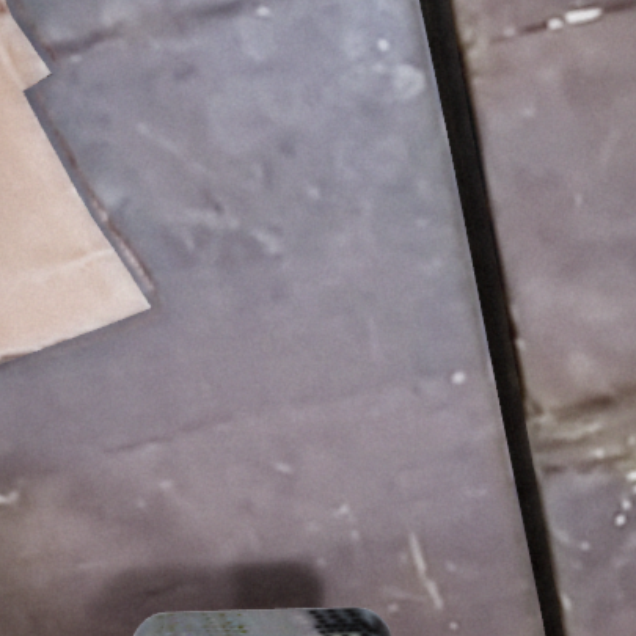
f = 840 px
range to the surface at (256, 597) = 0.199 m
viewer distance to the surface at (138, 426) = 0.190 m
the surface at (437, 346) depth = 0.195 m
